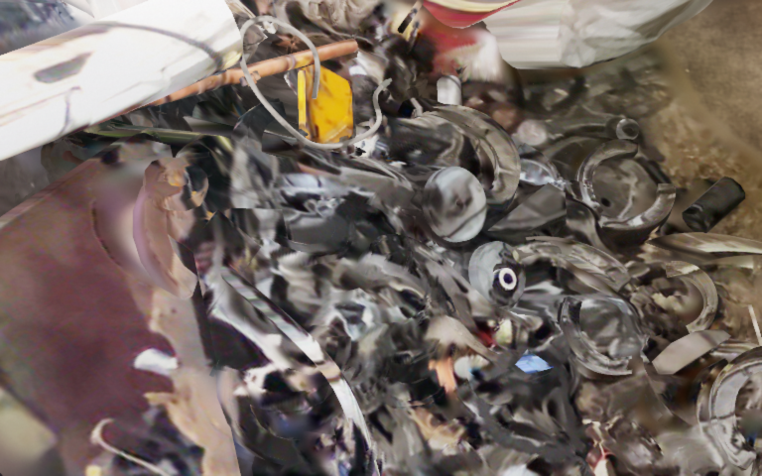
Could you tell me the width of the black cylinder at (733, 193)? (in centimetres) Around 3.7 centimetres
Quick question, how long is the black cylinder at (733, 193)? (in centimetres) Around 7.6 centimetres
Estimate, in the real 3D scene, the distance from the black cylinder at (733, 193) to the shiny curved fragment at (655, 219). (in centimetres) Around 9.9 centimetres
